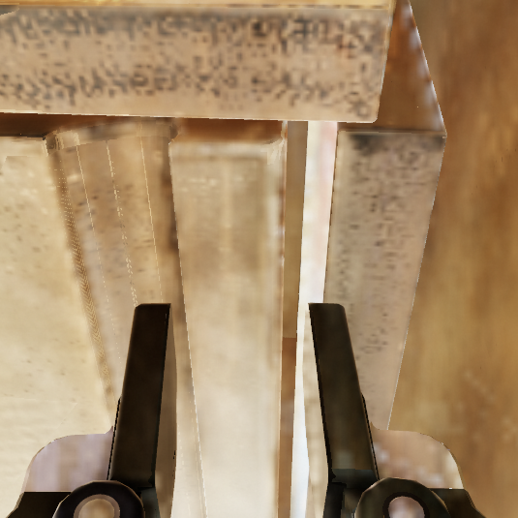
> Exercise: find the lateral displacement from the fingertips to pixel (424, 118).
Best guess: 3.2 centimetres right.
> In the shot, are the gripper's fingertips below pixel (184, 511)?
No.
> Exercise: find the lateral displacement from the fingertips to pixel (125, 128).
Best guess: 2.2 centimetres left.
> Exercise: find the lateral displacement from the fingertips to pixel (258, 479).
Best guess: 0.6 centimetres right.
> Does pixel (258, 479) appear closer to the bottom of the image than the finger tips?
Yes.
